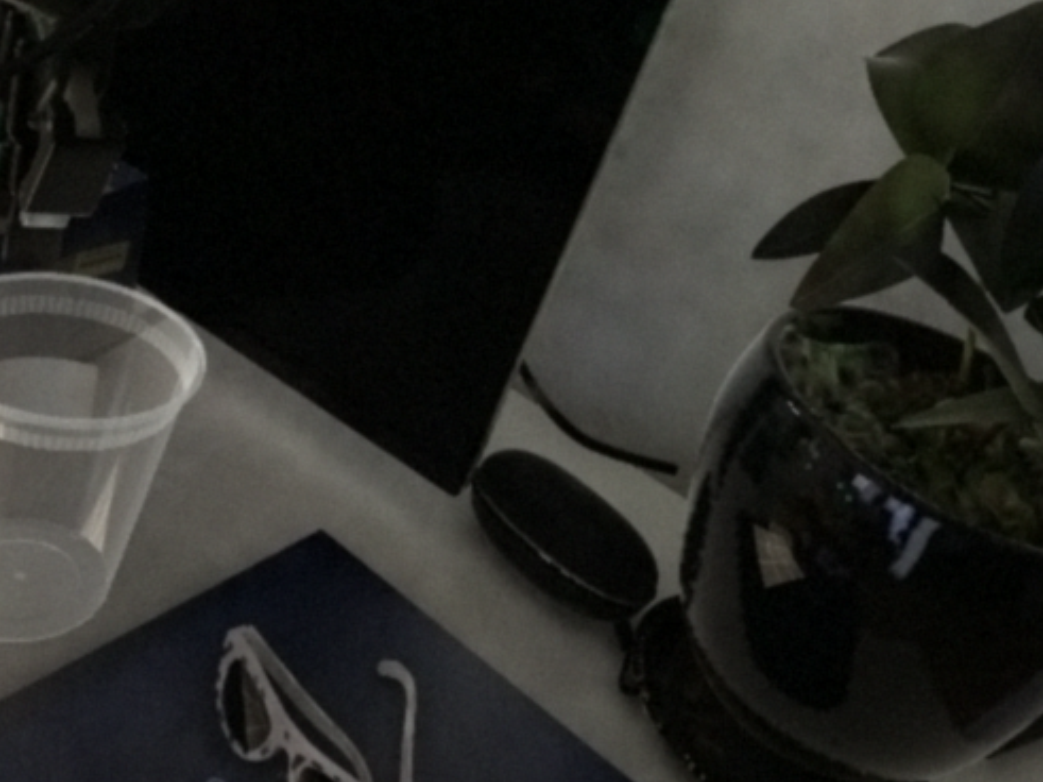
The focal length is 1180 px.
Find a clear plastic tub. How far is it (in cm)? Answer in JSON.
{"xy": [69, 413], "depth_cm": 59.9}
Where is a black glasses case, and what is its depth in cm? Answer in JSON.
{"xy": [597, 530], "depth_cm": 70.0}
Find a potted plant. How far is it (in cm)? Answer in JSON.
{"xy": [842, 536], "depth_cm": 52.2}
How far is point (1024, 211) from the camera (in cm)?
48.5
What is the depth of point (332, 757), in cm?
52.8
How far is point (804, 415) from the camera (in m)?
0.55
